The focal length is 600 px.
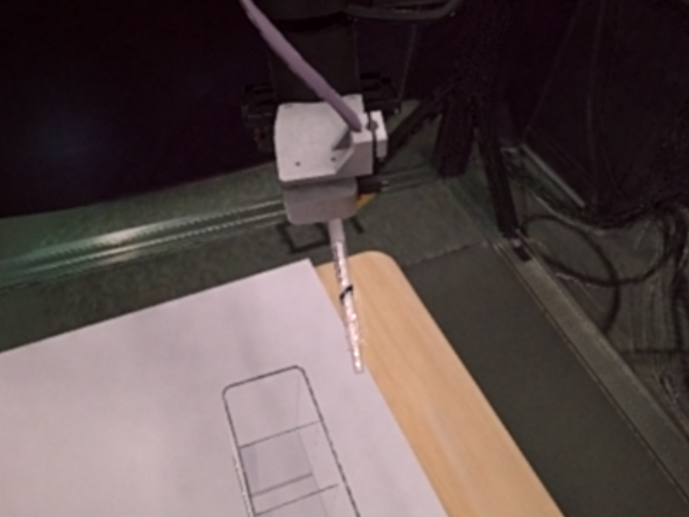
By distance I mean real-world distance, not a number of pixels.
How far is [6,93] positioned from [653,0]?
4.237 feet

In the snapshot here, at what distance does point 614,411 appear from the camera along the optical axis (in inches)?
51.24

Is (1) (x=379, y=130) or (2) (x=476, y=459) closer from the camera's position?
(1) (x=379, y=130)

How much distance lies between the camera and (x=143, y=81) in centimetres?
137.3

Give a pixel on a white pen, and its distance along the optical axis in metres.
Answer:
(350, 304), 0.427 metres

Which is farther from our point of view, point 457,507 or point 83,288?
point 83,288

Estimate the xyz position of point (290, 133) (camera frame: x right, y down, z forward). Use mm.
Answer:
(-31, -72, 343)

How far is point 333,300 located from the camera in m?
0.65

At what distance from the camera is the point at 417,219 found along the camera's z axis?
1.64 m

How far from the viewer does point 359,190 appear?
13.55 inches

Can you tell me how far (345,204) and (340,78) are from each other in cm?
8.6

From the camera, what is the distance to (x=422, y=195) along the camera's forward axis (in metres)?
1.71

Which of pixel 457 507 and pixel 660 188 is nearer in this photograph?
pixel 457 507

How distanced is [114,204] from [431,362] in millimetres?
1230

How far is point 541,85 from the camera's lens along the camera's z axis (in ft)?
5.54

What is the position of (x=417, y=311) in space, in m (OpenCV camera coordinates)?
(0.078, 0.055, 0.644)

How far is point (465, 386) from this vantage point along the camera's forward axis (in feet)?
1.93

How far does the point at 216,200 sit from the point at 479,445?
4.002ft
